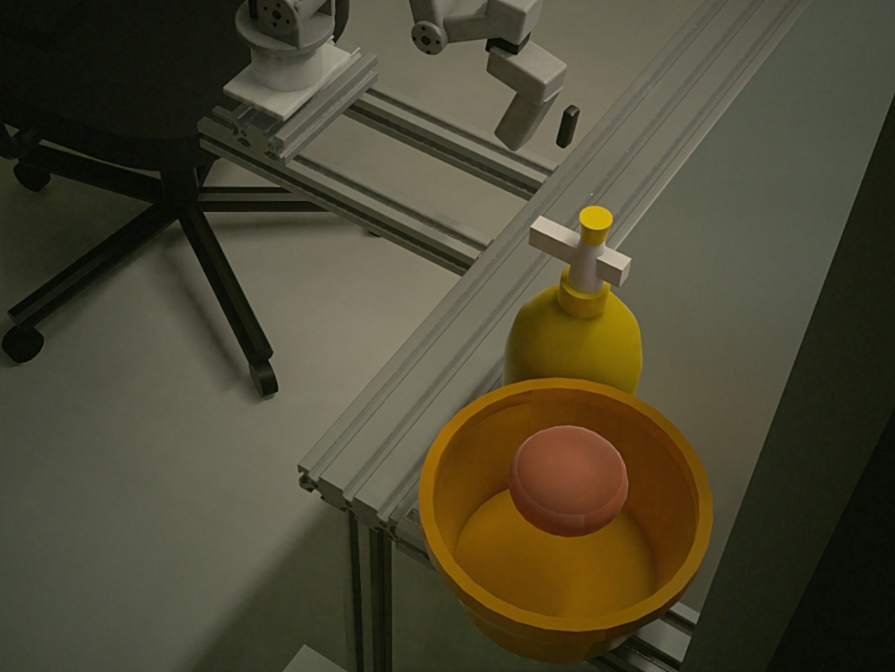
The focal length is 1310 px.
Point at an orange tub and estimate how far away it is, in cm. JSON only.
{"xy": [606, 534], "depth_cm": 90.9}
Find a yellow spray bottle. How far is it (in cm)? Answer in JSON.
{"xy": [583, 313], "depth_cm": 87.2}
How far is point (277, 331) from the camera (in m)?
2.01
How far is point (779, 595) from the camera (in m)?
0.46
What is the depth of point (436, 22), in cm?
97.8
